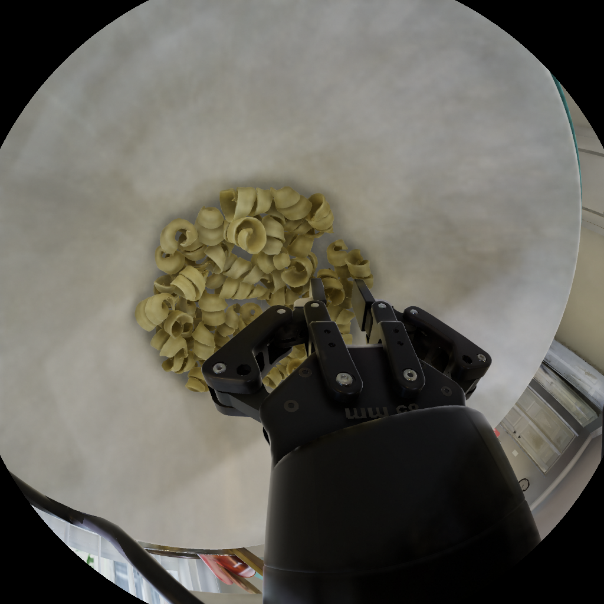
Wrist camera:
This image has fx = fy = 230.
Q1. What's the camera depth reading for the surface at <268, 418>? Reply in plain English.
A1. Measured from the camera, the surface at <268, 418> is 0.069 m away.

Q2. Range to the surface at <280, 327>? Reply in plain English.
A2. The surface at <280, 327> lies at roughly 0.115 m from the camera.

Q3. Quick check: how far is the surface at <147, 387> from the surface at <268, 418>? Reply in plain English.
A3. The direct distance between the surface at <147, 387> and the surface at <268, 418> works out to 0.124 m.

